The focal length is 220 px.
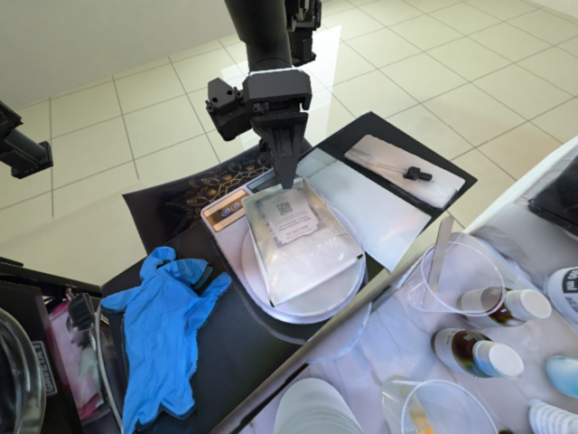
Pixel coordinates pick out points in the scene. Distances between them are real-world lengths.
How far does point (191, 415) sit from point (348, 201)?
31.7 cm

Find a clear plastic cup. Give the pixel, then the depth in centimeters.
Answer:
(466, 288), 24.2 centimeters

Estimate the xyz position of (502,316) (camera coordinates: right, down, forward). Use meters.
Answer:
(0.222, 0.104, 0.225)

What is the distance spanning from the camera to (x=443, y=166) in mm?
358

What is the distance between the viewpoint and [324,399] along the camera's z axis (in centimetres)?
17.7

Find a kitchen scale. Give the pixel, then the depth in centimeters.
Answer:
(236, 240), 28.7 centimeters

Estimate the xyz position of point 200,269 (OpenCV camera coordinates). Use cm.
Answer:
(-11.8, 7.0, 28.7)

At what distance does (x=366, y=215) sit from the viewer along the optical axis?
319 millimetres

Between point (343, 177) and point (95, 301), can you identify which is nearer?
point (343, 177)

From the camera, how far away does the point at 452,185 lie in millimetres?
329

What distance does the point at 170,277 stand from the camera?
0.934 feet

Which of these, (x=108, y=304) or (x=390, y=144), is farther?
(x=390, y=144)

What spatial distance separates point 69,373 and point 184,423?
28.9 centimetres

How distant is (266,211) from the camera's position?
277 millimetres

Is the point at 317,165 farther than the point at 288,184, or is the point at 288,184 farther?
the point at 317,165

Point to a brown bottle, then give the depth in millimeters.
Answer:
(455, 344), 221 millimeters

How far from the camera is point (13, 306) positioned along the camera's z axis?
0.972 feet

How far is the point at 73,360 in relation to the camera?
362 millimetres

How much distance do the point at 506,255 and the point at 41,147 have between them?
82.2cm

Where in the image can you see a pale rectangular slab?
(439, 188)

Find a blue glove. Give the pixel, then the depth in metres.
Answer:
(151, 391), 0.220 metres

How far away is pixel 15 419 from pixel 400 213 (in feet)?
1.658
